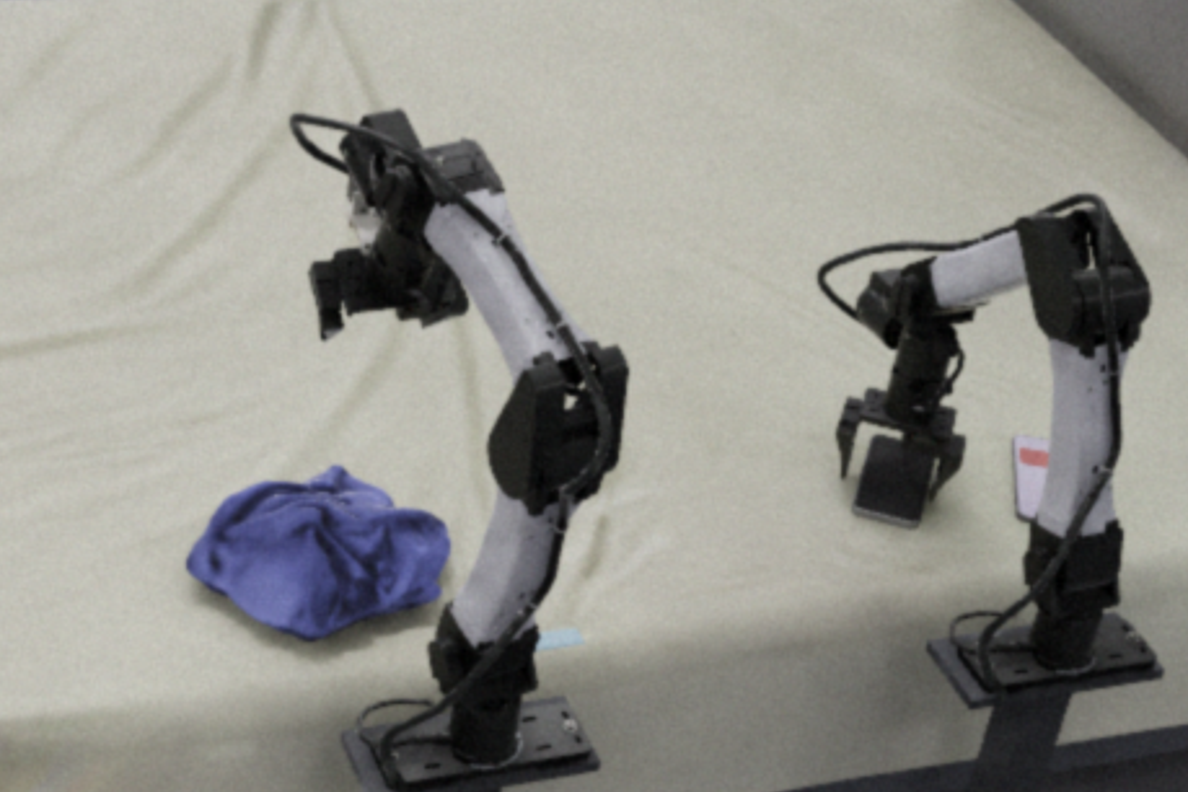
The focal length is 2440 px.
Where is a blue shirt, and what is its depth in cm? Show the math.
Position in the image: (254, 560)
Edges: (222, 502), (417, 605)
Size in the image = sqrt((417 - 222)^2 + (605 - 502)^2) = 221 px
Physical size: about 22.1 cm
Depth = focal length * physical size / size in the image = 2440 * 22.1 / 221 = 244.0 cm
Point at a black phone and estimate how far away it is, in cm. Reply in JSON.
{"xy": [881, 487], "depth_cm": 267.9}
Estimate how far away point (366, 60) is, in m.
3.394
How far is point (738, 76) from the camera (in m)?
3.488
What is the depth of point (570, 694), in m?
2.416
